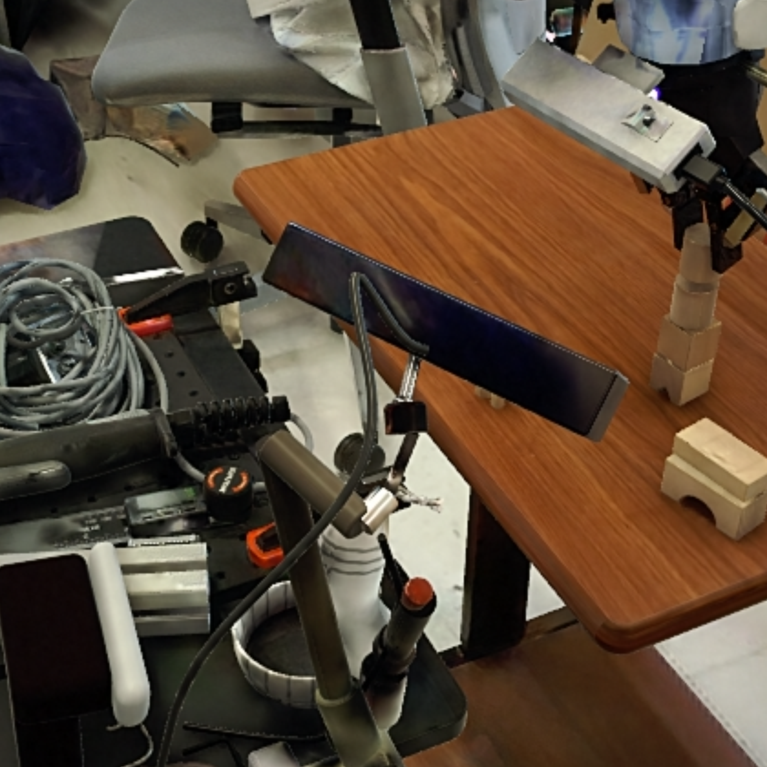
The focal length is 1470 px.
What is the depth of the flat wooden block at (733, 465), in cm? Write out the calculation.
Actual size ≈ 6.3 cm
Edges: (681, 430), (766, 487)
Apparent size = sqrt((766 - 681)^2 + (487 - 430)^2) = 102 px
Distance from the camera = focal length * actual size / apparent size = 1470 * 6.3 / 102 = 90.8 cm
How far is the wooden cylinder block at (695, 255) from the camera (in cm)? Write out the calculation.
Actual size ≈ 3.7 cm
Edges: (688, 228), (703, 282)
Apparent size = sqrt((703 - 688)^2 + (282 - 228)^2) = 56 px
Distance from the camera = focal length * actual size / apparent size = 1470 * 3.7 / 56 = 97.1 cm
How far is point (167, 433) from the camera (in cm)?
95.7
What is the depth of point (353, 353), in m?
2.111
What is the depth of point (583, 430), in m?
0.616
